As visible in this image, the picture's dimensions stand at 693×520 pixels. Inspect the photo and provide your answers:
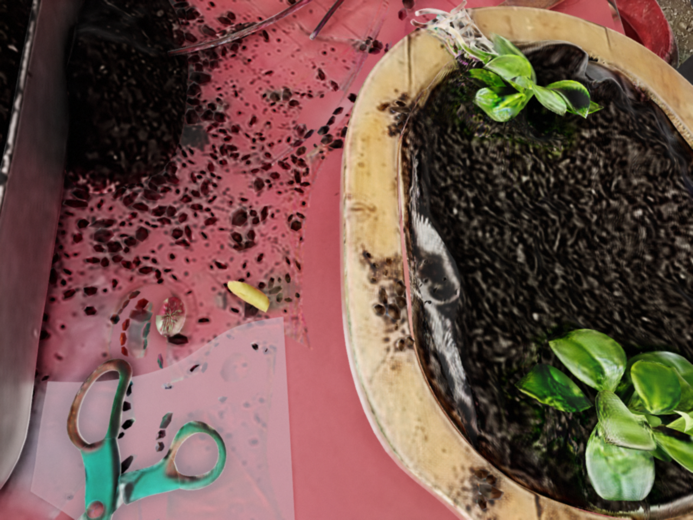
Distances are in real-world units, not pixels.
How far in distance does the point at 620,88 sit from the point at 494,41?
78mm

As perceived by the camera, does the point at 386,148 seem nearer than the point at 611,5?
Yes

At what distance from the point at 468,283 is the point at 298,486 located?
0.152 m

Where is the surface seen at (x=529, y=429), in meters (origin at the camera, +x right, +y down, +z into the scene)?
(0.079, 0.073, 0.216)

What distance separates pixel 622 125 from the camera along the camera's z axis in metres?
0.287

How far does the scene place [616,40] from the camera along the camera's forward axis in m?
0.311

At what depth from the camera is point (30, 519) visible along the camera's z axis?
26.1 centimetres

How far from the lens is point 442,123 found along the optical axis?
280 mm

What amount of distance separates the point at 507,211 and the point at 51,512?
289 mm

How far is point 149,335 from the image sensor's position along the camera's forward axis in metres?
0.303

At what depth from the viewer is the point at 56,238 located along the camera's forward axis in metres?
0.316

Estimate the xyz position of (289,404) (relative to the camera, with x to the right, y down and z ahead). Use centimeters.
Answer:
(-3.4, 8.7, 30.0)

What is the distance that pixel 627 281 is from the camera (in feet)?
0.881

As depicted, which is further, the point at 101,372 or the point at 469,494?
the point at 101,372

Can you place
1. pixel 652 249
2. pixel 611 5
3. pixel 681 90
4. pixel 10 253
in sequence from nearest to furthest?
pixel 10 253 < pixel 652 249 < pixel 681 90 < pixel 611 5

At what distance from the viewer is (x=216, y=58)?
38.1 centimetres

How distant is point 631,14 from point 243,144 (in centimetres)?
101.2
